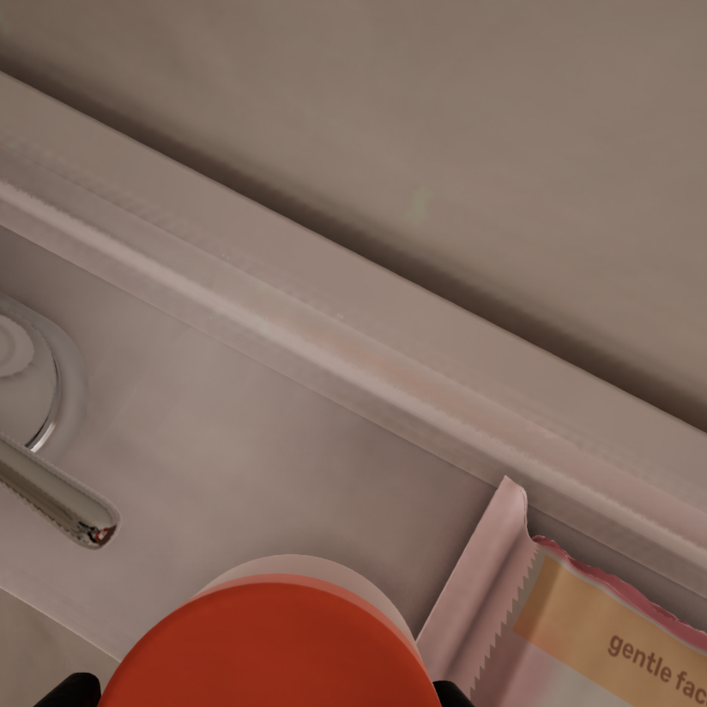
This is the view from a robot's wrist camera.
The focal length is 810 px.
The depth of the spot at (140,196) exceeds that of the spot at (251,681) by 50 millimetres.
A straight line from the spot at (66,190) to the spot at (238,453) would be 86 millimetres long.
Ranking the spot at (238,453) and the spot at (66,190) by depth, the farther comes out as the spot at (238,453).
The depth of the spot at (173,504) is 226 millimetres.
